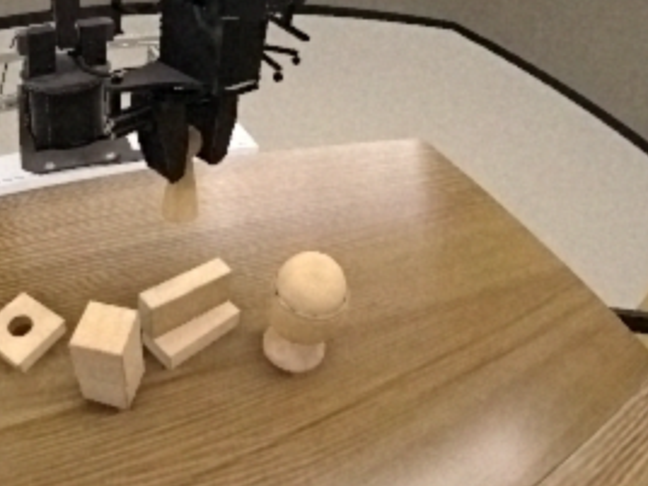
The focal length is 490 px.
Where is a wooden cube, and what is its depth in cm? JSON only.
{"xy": [95, 346], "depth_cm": 22.6}
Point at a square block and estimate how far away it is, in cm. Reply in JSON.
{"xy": [32, 349], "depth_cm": 27.0}
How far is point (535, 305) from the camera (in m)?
0.401
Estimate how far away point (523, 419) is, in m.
0.307
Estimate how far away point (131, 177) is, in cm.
43.5
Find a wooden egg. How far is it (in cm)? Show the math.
Pixel: (308, 296)
Edges: (276, 282), (345, 282)
Apparent size = 345 - 276 = 69 px
Real size ≈ 3.9 cm
Depth = focal length · real size / apparent size = 490 · 3.9 / 69 = 27.7 cm
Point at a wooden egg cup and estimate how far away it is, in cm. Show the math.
Pixel: (301, 342)
Edges: (268, 320), (335, 331)
Apparent size = √((335 - 268)² + (331 - 320)²) = 68 px
Real size ≈ 4.0 cm
Depth = focal length · real size / apparent size = 490 · 4.0 / 68 = 28.8 cm
